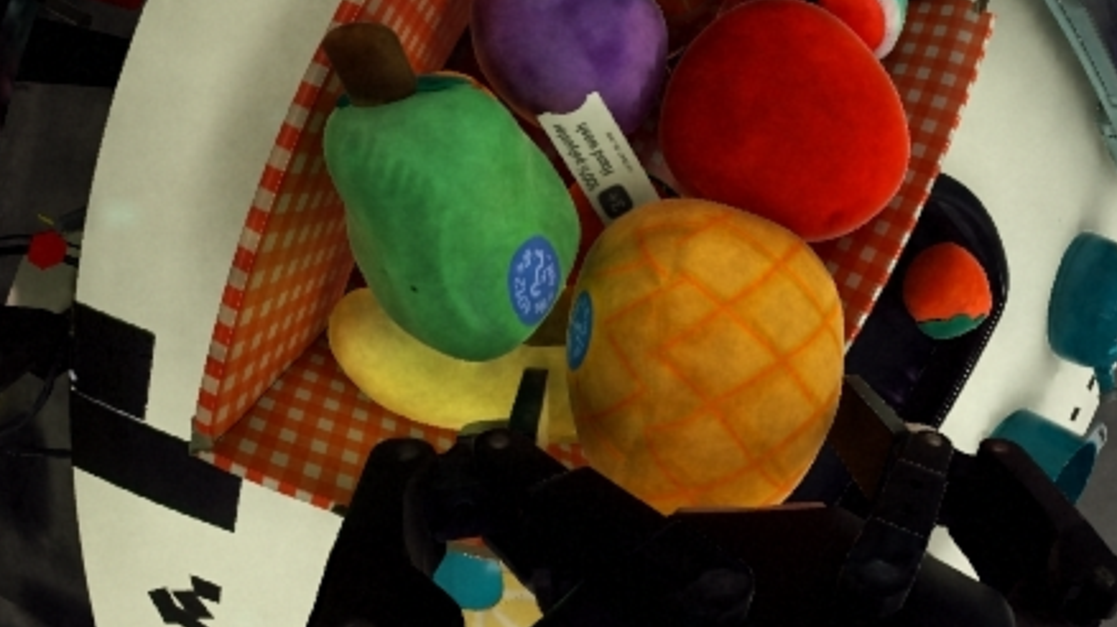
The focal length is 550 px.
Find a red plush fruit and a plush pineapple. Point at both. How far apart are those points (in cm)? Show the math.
Red plush fruit: at (751, 115), depth ≈ 13.1 cm
Plush pineapple: at (684, 375), depth ≈ 12.6 cm
Offset across the image ≈ 6.8 cm
Depth offset = 13.1 − 12.6 = 0.5 cm
Straight-line distance = √(offset across the image² + depth offset²) = √(6.8² + 0.5²) = 6.8 cm
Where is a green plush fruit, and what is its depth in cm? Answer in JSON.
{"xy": [462, 174], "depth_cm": 10.4}
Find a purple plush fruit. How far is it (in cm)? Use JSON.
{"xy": [531, 44], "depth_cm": 13.7}
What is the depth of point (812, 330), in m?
0.131
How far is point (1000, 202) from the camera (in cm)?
30.6
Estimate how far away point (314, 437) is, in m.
0.160
